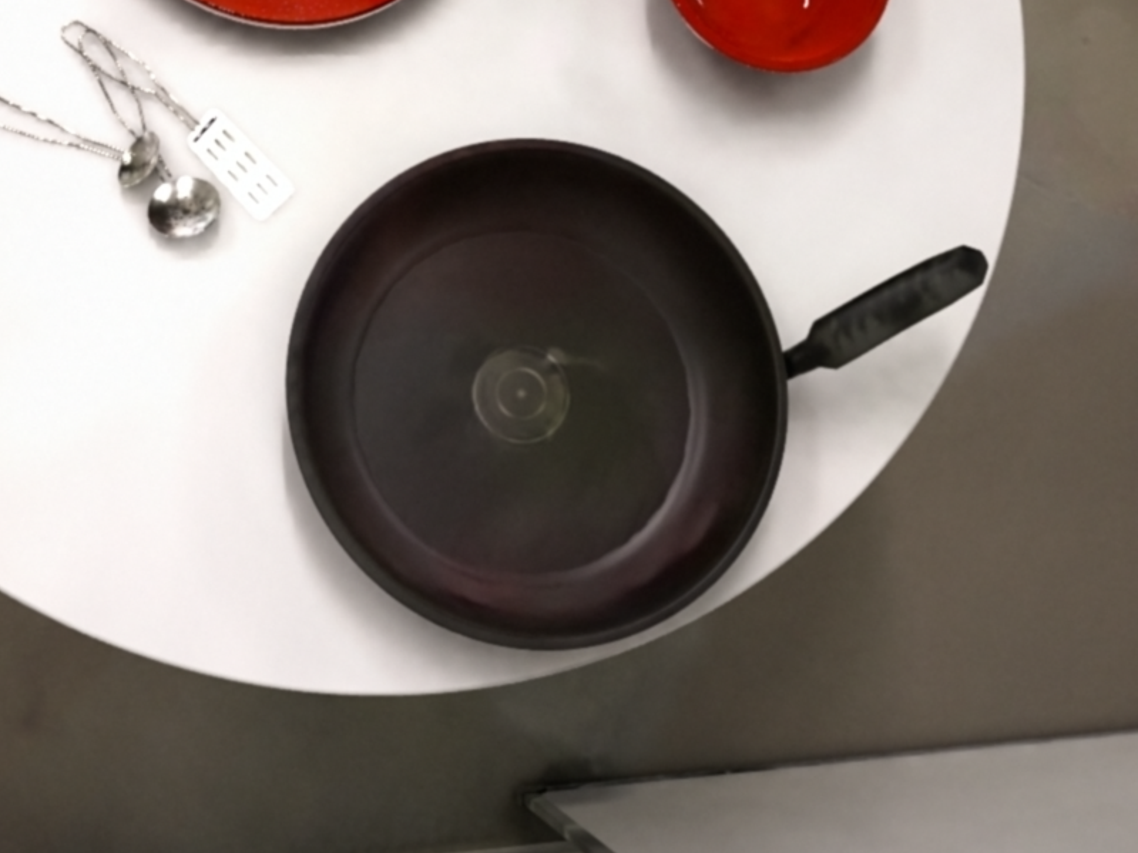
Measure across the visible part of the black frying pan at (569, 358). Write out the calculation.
Actual size ≈ 30.3 cm
Opposite edges: (546, 650), (669, 183)
Size in the image = √((669 - 546)² + (650 - 183)²) = 483 px
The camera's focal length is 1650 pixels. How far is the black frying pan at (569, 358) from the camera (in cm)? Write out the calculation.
Depth = focal length × actual size / size in the image = 1650 × 30.3 / 483 = 103.5 cm
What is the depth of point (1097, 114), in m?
2.033
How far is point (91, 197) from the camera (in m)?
1.024
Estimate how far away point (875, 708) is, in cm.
185.8
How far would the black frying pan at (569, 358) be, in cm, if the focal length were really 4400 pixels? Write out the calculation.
Depth = focal length × actual size / size in the image = 4400 × 30.3 / 483 = 276.0 cm
